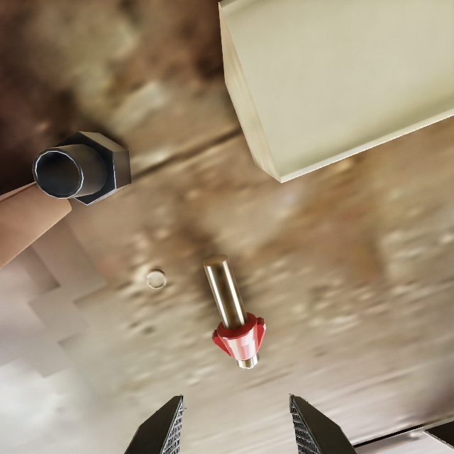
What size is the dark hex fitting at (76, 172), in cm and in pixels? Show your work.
True size ~ 3.2 cm
Edge pixels: (43, 191), (122, 147)
Size in the image = sqrt((122 - 43)**2 + (191 - 147)**2) = 90 px
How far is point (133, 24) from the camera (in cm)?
9.3
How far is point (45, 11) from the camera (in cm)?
9.2
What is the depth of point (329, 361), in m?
0.14
